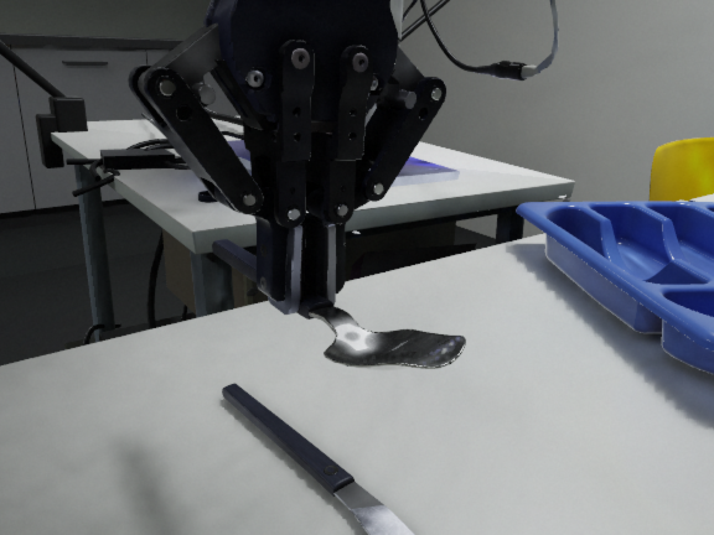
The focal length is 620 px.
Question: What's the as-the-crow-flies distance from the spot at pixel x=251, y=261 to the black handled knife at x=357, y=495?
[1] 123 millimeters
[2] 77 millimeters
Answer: 1

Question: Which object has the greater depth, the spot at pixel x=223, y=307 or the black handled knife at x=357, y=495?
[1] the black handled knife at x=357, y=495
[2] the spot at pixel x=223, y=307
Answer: 2

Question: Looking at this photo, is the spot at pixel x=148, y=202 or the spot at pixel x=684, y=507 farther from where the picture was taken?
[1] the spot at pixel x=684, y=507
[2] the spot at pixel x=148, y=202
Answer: 2

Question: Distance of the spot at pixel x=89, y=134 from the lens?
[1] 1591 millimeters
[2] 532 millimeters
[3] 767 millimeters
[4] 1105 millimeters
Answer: 4

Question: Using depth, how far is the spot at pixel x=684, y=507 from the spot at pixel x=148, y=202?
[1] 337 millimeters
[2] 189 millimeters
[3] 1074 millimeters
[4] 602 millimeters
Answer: 4

